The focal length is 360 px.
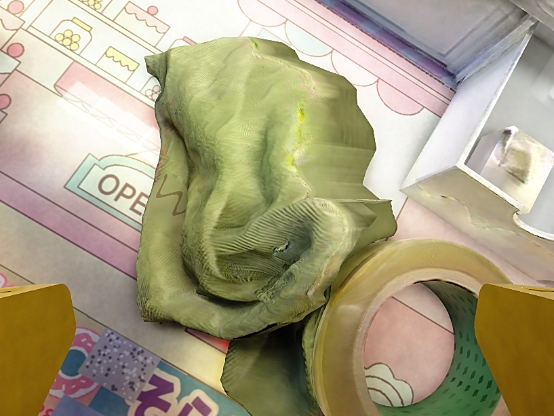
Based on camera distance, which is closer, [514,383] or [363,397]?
[514,383]

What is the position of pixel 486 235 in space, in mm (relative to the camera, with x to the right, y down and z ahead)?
(126, 17, 215)

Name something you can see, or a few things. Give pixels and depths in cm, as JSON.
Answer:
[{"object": "green cloth", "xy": [218, 246], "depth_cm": 16.5}]

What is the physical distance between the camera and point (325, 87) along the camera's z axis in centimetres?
20.8

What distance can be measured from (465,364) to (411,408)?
0.040 m

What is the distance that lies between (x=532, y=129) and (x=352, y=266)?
0.166 meters

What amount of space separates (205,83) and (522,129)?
0.680ft

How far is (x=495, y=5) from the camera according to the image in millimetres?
184

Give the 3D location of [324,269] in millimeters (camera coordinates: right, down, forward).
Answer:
(20, 26, 151)

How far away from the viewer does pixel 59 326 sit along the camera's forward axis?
0.082 meters

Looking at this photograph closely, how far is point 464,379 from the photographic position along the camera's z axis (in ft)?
0.659

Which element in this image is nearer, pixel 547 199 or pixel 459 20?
pixel 459 20

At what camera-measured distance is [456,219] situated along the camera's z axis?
0.716 ft

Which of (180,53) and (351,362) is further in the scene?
(180,53)

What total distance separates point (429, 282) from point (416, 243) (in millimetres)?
40

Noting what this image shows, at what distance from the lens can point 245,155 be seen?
6.94 inches

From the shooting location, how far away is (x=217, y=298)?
0.602 ft

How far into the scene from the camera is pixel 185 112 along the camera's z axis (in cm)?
18.5
